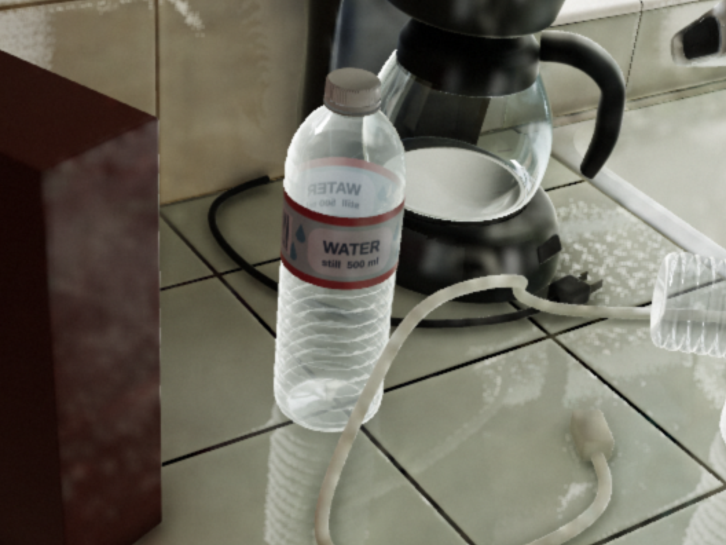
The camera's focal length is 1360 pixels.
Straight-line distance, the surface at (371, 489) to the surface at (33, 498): 18.0 centimetres.
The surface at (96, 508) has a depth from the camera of 62.1 centimetres.
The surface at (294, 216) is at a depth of 67.8 centimetres.
